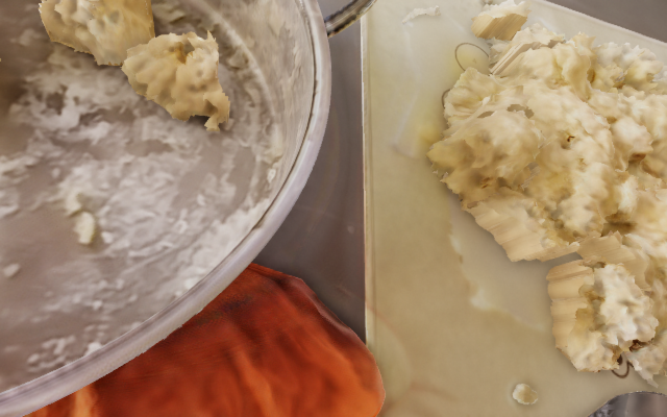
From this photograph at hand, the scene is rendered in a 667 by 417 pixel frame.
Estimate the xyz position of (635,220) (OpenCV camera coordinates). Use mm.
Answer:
(249, 10, 318)

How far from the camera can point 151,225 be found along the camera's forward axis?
22.8cm

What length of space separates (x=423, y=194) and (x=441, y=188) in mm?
19

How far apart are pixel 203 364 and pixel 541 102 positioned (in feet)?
1.076

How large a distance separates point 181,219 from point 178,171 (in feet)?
0.108

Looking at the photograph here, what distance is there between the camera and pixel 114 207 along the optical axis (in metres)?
0.226

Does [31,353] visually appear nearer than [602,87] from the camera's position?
Yes

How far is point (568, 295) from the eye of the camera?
11.31 inches

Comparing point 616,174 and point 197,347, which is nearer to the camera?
point 197,347

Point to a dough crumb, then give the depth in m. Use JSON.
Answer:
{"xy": [532, 396], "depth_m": 0.257}

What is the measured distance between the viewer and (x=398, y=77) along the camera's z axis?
1.119 feet

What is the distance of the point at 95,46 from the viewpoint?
24.7 cm

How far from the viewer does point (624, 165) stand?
0.348 m

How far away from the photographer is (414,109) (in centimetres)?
33.2

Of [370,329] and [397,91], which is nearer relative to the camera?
[370,329]

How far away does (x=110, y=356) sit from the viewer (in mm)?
120

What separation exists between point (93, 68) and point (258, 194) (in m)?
0.139

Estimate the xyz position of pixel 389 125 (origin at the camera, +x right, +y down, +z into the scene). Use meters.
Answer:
(0.046, -0.068, 0.317)
